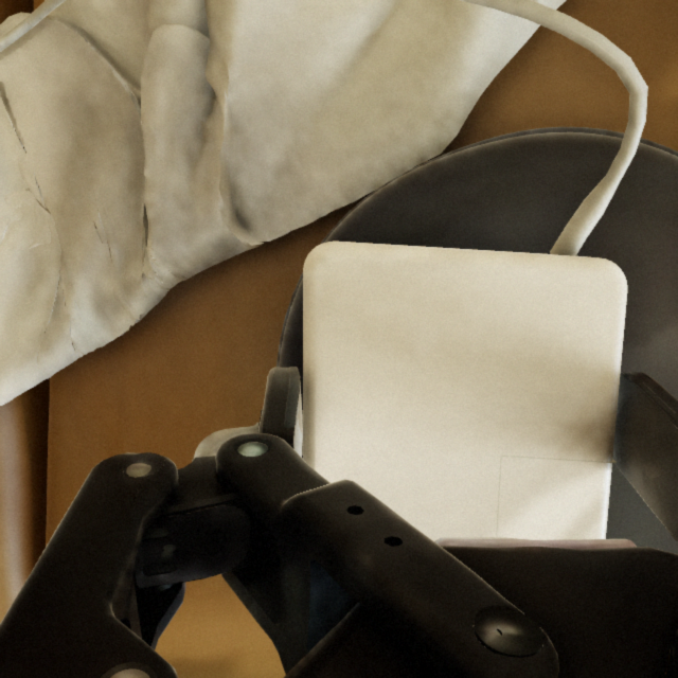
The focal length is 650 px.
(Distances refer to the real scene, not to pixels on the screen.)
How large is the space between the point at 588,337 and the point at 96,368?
23.2 cm

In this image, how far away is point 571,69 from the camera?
261mm

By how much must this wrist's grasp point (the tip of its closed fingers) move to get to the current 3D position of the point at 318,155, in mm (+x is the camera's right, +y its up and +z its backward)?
(-35, 82, -75)

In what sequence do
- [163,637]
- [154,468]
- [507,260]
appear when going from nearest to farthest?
1. [154,468]
2. [507,260]
3. [163,637]

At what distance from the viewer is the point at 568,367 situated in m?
0.15

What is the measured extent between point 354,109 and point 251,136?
0.04m

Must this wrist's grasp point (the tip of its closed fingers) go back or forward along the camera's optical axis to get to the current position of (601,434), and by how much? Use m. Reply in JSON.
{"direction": "back", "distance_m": 0.020}

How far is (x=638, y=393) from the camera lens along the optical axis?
144mm

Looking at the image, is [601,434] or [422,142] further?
[422,142]

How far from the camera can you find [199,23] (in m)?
0.24

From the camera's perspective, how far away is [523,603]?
0.08m

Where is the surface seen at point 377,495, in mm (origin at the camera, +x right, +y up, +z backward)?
(9, -37, -152)

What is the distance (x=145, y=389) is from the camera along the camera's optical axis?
295mm

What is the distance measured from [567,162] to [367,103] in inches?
3.27

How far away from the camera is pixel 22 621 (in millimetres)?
76

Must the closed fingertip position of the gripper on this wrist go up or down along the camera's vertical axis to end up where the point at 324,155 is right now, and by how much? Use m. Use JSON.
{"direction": "up", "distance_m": 0.082}

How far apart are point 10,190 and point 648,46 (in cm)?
27.5

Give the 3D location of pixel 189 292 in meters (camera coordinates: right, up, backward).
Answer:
(-0.066, 0.020, -0.285)

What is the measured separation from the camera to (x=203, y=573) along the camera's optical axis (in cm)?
11.1

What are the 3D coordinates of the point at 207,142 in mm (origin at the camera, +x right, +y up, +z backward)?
(-49, 73, -241)

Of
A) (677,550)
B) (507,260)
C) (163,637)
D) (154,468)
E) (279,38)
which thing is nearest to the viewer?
(154,468)

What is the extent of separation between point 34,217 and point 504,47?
0.677 ft

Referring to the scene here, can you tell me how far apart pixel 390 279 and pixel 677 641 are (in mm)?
89

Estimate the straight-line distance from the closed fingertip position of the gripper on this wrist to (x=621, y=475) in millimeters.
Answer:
73

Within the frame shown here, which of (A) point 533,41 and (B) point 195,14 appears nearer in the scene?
(B) point 195,14

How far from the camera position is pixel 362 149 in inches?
9.50

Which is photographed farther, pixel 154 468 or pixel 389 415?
pixel 389 415
